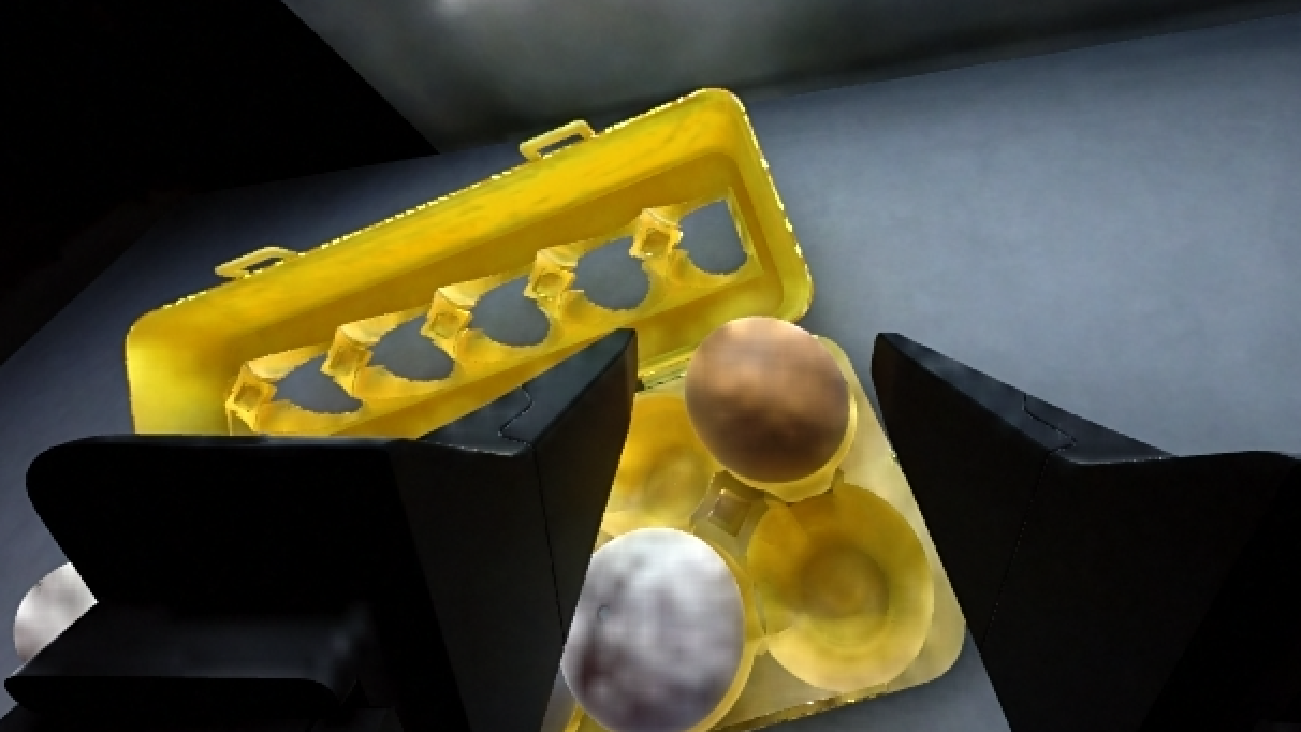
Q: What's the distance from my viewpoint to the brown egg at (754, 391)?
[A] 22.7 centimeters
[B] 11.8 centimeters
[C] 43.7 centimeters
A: [B]
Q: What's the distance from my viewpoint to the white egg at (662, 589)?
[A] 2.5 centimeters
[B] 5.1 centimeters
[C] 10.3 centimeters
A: [C]
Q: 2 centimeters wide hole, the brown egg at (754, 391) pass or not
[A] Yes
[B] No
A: [B]
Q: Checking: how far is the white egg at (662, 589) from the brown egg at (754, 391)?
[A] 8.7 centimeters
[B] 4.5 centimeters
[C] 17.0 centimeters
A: [B]
